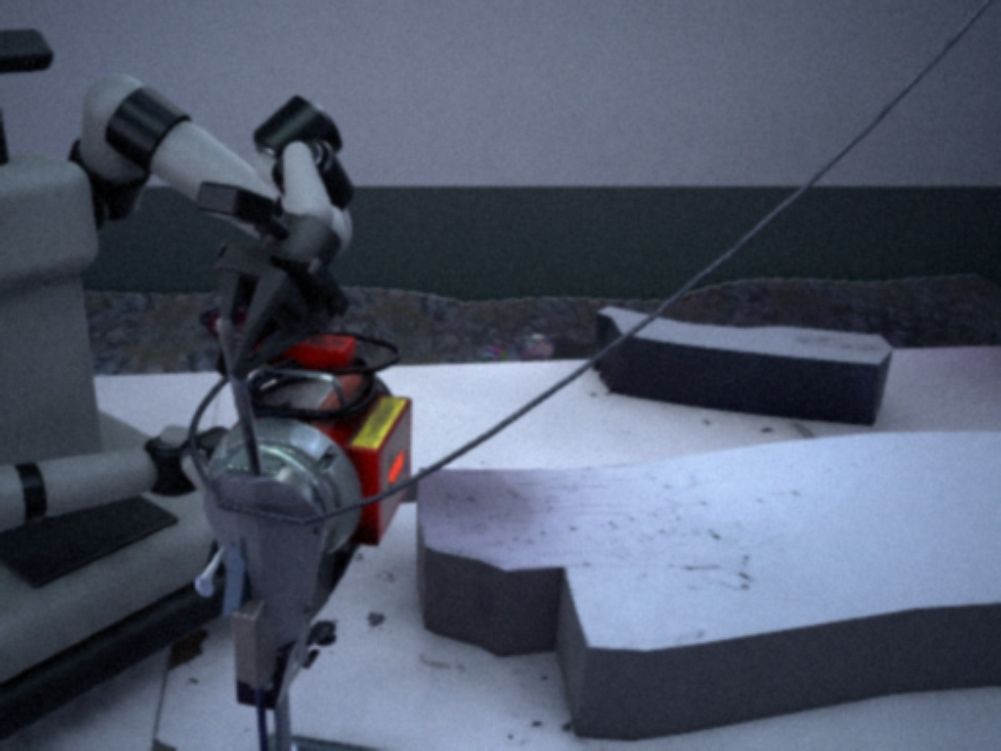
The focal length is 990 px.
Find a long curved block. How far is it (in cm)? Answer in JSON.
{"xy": [855, 388], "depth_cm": 206.9}
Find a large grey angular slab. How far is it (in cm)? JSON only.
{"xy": [673, 530], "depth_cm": 142.3}
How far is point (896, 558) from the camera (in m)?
1.382
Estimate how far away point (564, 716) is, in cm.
127.4
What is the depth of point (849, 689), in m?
1.306
